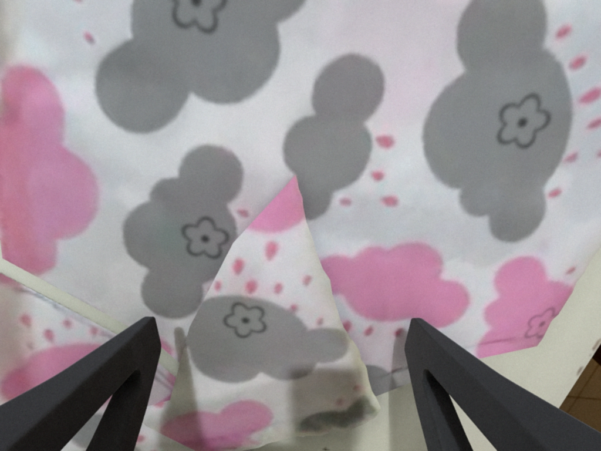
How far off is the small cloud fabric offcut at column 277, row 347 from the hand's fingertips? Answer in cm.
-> 2.1 centimeters
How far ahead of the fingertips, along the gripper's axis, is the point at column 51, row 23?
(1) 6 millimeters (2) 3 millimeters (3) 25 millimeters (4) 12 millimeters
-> 3
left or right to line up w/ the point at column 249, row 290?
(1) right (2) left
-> 2
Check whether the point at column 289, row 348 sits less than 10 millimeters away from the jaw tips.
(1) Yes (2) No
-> 2
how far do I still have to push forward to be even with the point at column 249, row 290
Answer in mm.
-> 13 millimeters
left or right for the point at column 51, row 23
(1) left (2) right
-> 1
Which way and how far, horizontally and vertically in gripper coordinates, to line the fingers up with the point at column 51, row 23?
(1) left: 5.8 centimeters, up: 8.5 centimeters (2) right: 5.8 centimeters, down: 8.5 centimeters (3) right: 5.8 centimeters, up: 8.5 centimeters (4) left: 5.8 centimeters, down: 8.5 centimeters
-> 1
